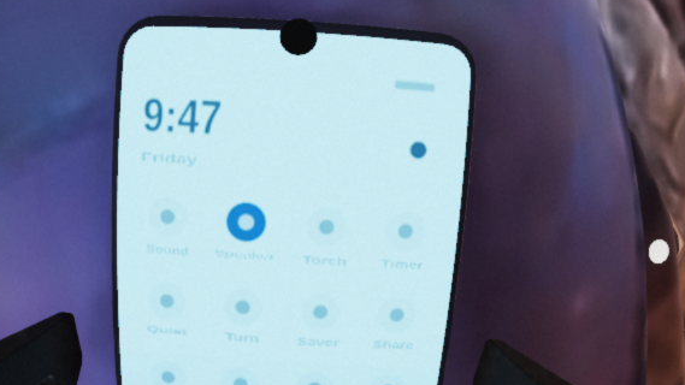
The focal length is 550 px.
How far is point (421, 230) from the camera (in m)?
0.106
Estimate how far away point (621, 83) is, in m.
0.140
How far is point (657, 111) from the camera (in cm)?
14.4
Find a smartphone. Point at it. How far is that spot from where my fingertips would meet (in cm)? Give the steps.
Where the fingertips would meet: pixel (277, 355), depth: about 11.3 cm
Smartphone: pixel (344, 256), depth: about 10.6 cm
Ahead = object depth - fingertip depth = 10.6 - 11.3 = -0.7 cm
Right of the fingertips: about 1.4 cm
Down from the fingertips: about -2.2 cm
Total distance = sqrt(ahead^2 + right^2 + down^2) = sqrt((-0.7)^2 + 1.4^2 + (-2.2)^2) = 2.7 cm
